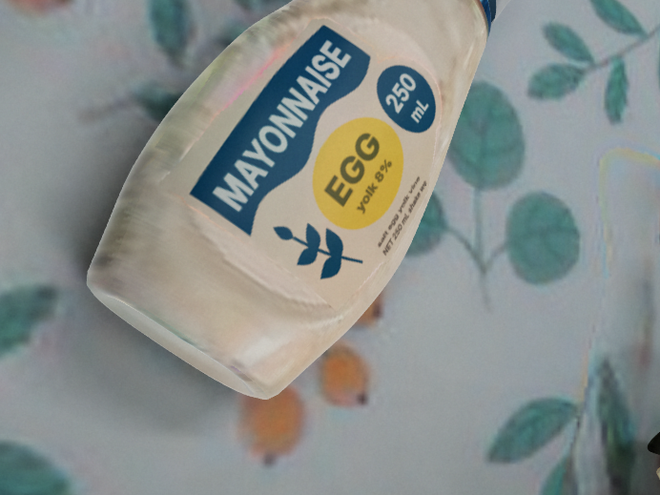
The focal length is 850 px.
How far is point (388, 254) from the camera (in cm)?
21.3
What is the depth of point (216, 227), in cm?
18.8
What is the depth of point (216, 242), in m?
0.187
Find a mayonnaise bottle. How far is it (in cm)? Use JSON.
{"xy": [194, 223], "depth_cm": 18.7}
